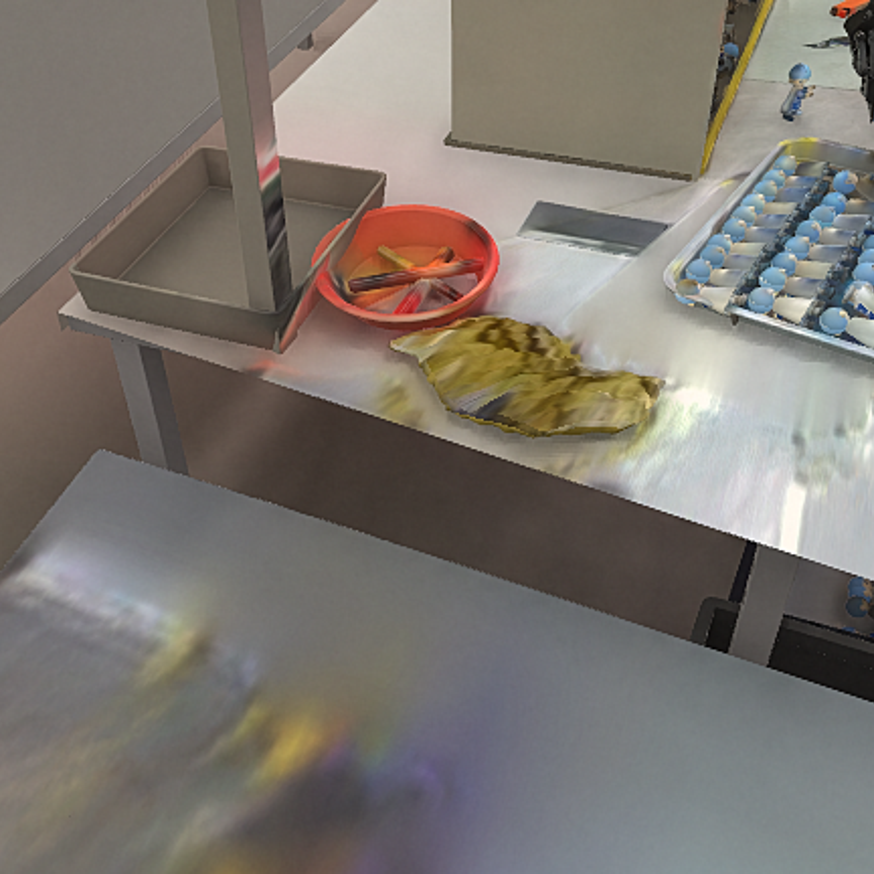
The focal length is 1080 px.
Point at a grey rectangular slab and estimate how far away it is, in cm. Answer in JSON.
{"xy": [571, 219], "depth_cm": 115.6}
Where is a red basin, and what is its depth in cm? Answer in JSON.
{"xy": [383, 268], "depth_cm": 110.8}
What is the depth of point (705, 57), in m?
1.113
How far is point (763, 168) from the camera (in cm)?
117.0
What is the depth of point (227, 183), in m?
1.244
